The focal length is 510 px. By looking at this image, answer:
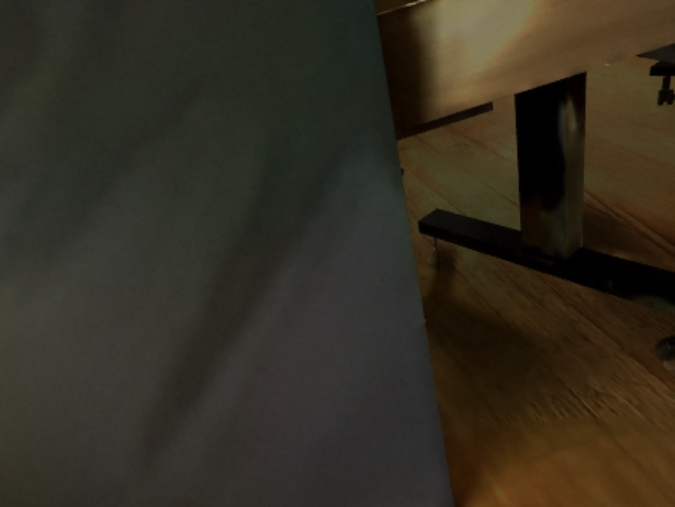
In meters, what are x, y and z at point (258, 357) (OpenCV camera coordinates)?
(-0.083, 0.109, 0.529)

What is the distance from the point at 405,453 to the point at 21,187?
531 millimetres

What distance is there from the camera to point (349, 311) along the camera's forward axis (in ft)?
1.743

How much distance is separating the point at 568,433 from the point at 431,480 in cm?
29.0

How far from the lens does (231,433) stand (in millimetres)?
570

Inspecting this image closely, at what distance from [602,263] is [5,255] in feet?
3.187

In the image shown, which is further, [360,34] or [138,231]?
[138,231]

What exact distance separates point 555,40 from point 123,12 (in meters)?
0.386

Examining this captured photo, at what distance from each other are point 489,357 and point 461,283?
0.250m

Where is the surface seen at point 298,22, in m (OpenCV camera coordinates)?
(-0.031, -0.176, 0.388)

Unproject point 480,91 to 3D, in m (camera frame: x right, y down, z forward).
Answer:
(0.134, -0.154, 0.505)

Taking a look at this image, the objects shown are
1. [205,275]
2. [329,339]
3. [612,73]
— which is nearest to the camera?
[205,275]

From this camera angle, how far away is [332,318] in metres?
0.530

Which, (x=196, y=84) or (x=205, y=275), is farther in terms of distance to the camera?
(x=205, y=275)

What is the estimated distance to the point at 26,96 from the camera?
1.180 feet

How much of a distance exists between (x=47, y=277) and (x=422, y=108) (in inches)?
14.81

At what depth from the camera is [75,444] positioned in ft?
1.710

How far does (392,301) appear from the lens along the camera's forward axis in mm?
539

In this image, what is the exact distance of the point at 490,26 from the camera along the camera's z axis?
47.8 centimetres

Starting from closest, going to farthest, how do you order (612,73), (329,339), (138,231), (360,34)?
(360,34) → (138,231) → (329,339) → (612,73)

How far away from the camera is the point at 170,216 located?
0.432m

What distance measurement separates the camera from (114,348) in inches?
18.87
